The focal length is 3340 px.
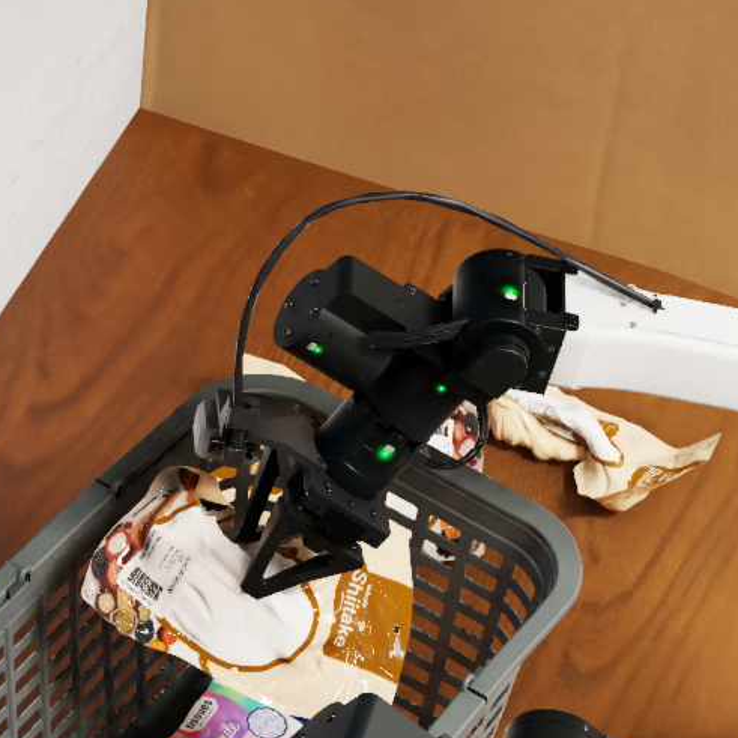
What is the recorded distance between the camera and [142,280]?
2.796 meters

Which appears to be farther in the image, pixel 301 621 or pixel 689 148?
pixel 689 148

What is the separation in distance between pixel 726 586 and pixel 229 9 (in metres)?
0.666

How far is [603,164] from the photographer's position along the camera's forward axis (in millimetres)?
2818

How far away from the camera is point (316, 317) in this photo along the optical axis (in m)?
2.054

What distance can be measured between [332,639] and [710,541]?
537 millimetres

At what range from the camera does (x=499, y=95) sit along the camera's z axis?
2.808m

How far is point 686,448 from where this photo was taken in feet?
8.845

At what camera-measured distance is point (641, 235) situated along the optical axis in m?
2.855

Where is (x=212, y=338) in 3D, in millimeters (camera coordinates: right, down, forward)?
(-129, -25, 2752)

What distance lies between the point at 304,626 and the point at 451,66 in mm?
761

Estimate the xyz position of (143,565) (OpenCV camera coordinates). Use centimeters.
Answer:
(-14.6, 12.7, 216.8)

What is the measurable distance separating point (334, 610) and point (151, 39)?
0.857m

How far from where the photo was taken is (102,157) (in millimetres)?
2898

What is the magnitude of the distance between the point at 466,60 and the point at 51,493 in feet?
1.706

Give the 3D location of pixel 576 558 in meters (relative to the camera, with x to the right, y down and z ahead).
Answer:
(0.137, 0.125, 2.226)

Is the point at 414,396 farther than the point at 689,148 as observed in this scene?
No

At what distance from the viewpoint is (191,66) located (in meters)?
2.908

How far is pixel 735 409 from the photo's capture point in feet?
6.887

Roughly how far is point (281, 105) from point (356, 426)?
832mm
